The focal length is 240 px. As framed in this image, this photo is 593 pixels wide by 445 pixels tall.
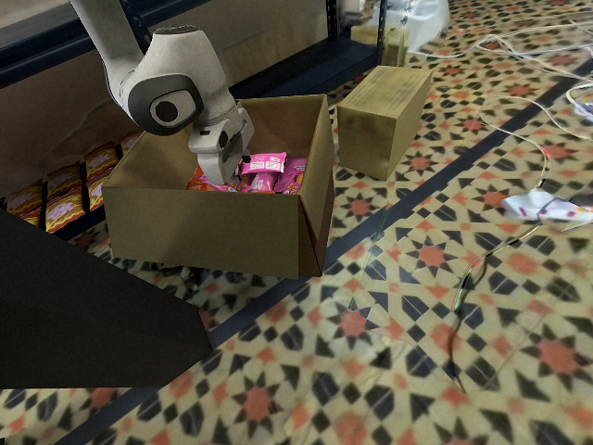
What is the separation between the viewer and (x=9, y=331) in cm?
27.2

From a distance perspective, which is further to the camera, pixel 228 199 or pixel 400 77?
pixel 400 77

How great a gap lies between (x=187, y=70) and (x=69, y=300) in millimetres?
372

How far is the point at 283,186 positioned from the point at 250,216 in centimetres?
25.1

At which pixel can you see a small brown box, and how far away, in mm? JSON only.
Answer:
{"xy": [384, 137], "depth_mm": 698}

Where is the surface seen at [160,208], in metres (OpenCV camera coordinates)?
(-0.268, -0.028, 0.469)

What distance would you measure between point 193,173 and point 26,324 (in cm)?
55.8

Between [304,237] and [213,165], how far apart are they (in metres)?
0.232

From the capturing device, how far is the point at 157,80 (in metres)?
0.356

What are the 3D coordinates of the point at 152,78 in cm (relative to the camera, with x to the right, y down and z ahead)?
(-21.5, -21.5, 35.5)

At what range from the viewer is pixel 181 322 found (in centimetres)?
55.9

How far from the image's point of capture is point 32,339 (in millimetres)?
296

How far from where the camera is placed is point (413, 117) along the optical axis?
2.539 feet

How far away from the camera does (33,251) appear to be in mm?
313

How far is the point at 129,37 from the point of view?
39.3 cm

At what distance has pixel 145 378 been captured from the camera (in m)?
0.518

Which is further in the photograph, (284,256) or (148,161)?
(148,161)

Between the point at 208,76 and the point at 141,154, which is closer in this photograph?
the point at 208,76
